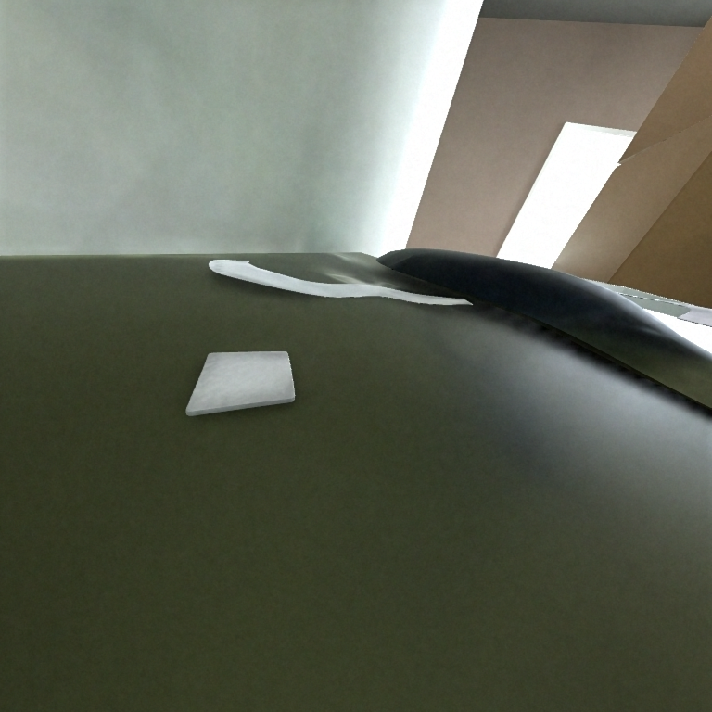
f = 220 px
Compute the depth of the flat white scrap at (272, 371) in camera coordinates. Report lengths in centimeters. 7.6 cm
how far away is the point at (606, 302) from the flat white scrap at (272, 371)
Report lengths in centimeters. 27.8 cm
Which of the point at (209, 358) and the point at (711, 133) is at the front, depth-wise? the point at (209, 358)
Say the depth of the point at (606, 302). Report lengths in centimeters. 19.3 cm
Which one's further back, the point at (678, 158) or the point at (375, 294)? the point at (678, 158)
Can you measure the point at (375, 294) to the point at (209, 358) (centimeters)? 15.6 cm
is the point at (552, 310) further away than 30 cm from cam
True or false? false
